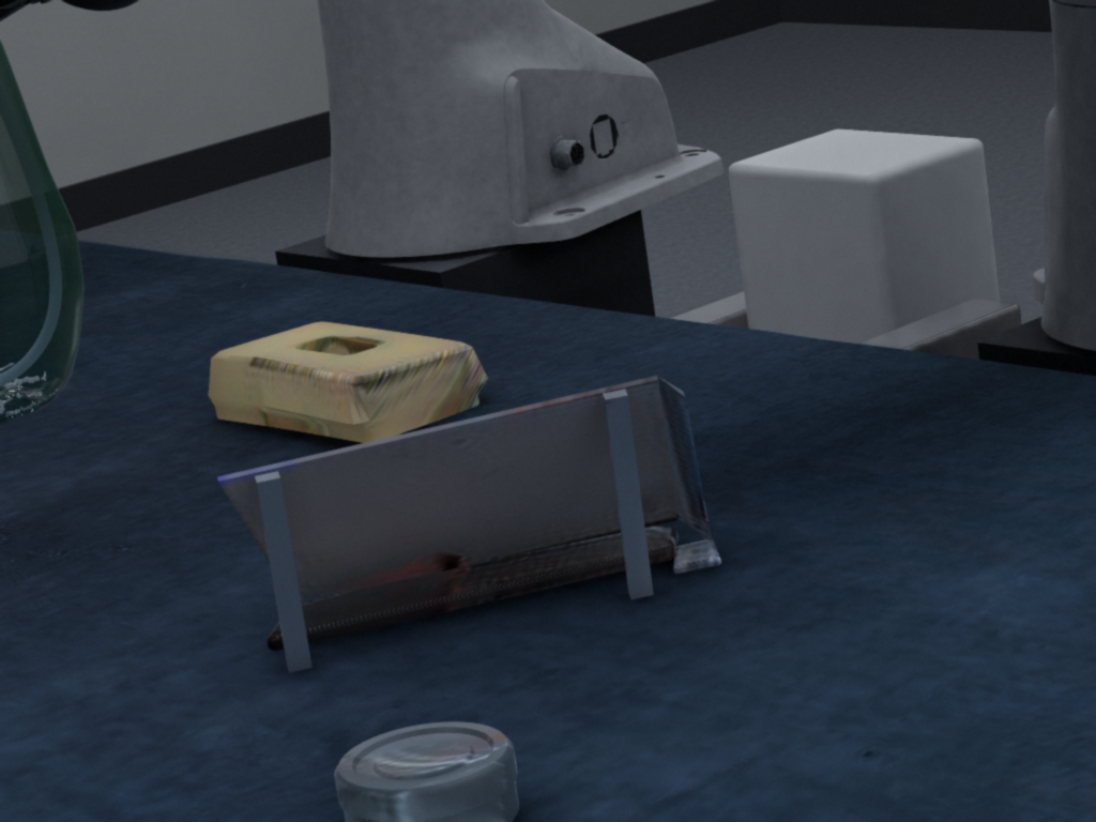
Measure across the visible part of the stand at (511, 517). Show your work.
Actual size ≈ 15.7 cm
Edge pixels: (271, 573), (699, 474)
Size in the image = √((699 − 271)² + (573 − 474)²) = 439 px
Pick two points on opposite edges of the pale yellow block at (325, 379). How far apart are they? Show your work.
Actual size ≈ 12.1 cm
Edge pixels: (210, 363), (479, 401)
Size in the image = √((479 − 210)² + (401 − 363)²) = 272 px
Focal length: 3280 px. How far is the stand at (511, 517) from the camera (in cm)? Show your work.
Depth = focal length × actual size ÷ size in the image = 3280 × 15.7 ÷ 439 = 117.3 cm
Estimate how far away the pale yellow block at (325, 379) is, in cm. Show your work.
Depth = focal length × actual size ÷ size in the image = 3280 × 12.1 ÷ 272 = 145.9 cm
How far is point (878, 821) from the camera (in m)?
0.921
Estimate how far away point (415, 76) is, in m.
1.677
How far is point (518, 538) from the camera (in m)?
1.151
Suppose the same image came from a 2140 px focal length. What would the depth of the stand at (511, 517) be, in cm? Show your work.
Depth = focal length × actual size ÷ size in the image = 2140 × 15.7 ÷ 439 = 76.5 cm
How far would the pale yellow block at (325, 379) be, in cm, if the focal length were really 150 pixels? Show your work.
Depth = focal length × actual size ÷ size in the image = 150 × 12.1 ÷ 272 = 6.7 cm
